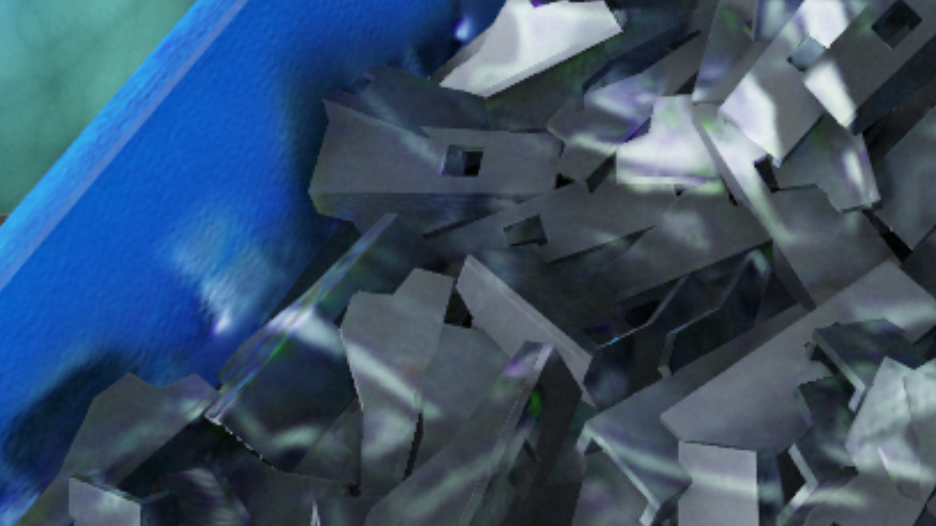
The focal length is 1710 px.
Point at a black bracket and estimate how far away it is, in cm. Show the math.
Location: (516, 444)
Opposite edges: (416, 471), (530, 517)
Size in the image = √((530 − 416)² + (517 − 471)²) = 123 px
True size ≈ 1.9 cm
Distance = focal length × true size ÷ size in the image = 1710 × 1.9 ÷ 123 = 26.4 cm
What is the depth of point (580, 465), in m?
0.288
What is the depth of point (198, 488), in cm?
28.5
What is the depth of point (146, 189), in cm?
29.7
